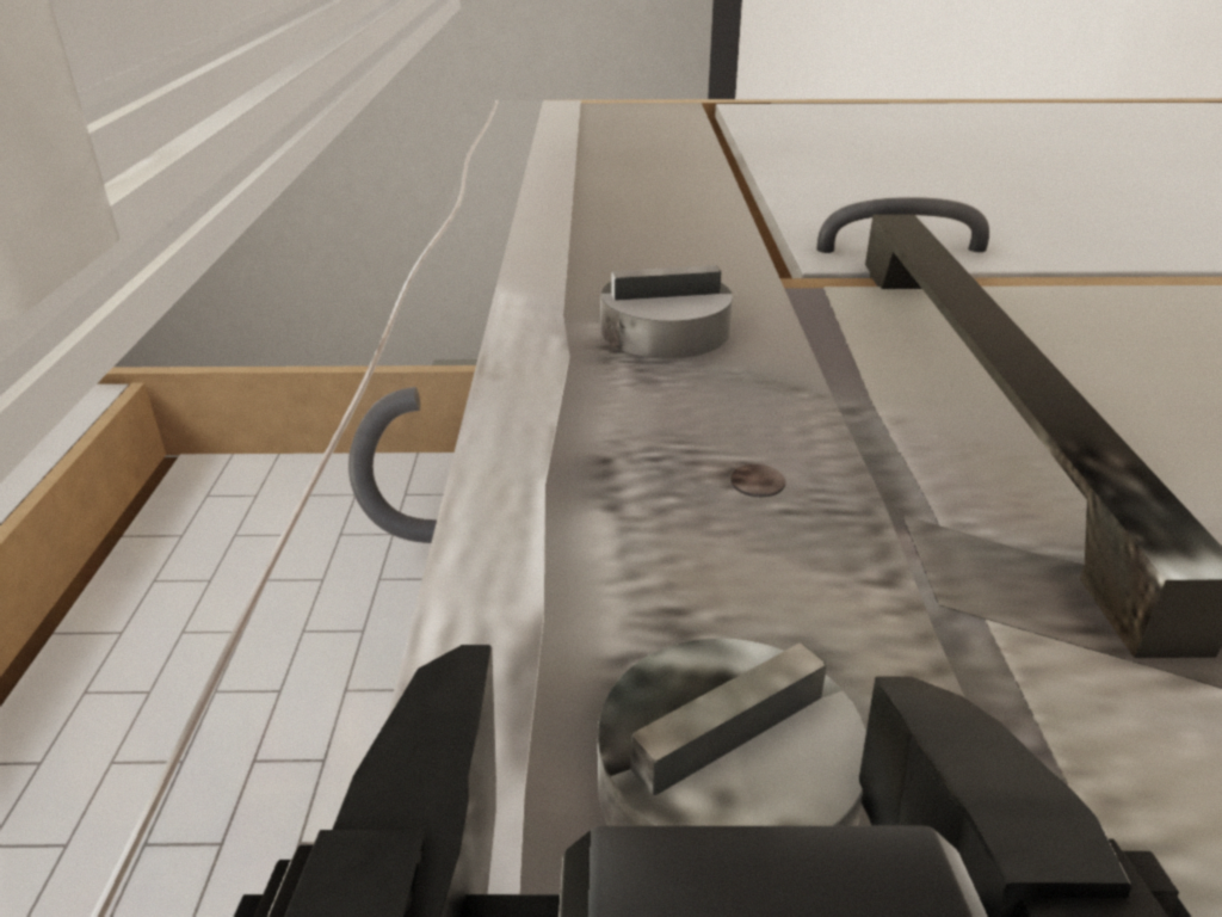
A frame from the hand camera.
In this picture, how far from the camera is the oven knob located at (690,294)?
Somewhere near 11.5 inches.
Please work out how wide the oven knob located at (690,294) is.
My estimate is 1.6 inches.
